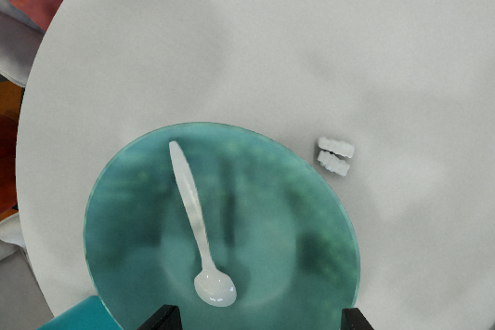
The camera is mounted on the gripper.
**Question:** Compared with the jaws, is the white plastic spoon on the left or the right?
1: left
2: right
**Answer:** 1

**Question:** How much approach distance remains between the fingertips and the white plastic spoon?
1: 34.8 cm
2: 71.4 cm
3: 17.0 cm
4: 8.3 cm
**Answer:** 4

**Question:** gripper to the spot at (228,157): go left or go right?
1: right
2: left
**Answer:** 2

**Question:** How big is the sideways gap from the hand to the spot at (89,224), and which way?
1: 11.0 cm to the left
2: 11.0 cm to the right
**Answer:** 1

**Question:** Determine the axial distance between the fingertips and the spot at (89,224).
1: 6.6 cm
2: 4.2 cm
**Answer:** 2

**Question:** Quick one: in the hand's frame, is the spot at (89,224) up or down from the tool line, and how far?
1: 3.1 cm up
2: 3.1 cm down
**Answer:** 1

